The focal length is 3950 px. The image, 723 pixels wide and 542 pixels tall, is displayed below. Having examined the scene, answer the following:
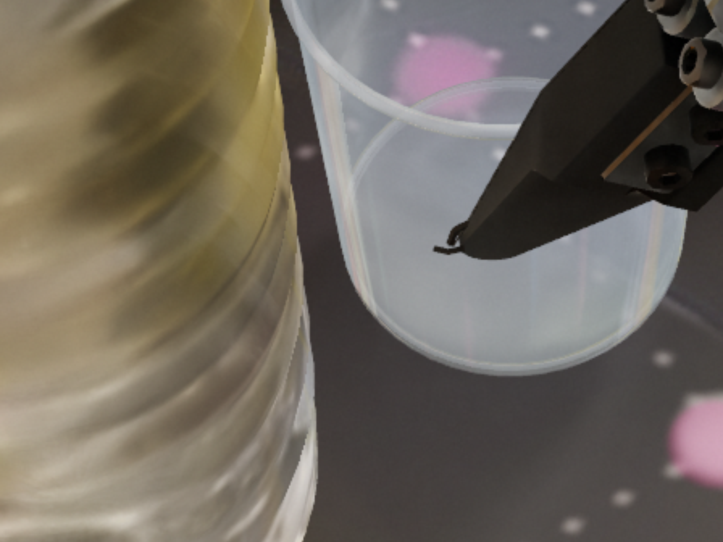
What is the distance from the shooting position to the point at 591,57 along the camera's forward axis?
45.6 cm

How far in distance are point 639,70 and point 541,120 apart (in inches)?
0.88

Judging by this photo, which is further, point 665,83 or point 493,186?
point 493,186

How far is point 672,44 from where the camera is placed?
442 mm

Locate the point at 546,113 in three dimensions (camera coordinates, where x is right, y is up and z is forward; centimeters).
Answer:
(2.2, 1.8, 46.3)

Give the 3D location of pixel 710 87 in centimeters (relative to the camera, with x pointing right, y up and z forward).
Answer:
(3.8, 2.0, 42.8)

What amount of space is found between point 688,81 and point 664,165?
2.7cm

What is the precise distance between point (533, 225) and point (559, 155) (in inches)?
1.03

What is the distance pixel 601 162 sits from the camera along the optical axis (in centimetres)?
45.6

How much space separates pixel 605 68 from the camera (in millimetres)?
452

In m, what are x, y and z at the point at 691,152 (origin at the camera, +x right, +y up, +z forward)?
(0.038, 0.014, 0.457)

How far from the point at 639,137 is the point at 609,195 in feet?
0.072

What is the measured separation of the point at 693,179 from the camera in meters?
0.462

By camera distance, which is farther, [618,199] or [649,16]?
[618,199]

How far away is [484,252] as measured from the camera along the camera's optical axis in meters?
0.493

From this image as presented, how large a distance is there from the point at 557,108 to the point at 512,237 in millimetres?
31

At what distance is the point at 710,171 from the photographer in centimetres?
46.0

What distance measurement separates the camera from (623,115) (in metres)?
0.448

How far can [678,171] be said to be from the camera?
17.89 inches
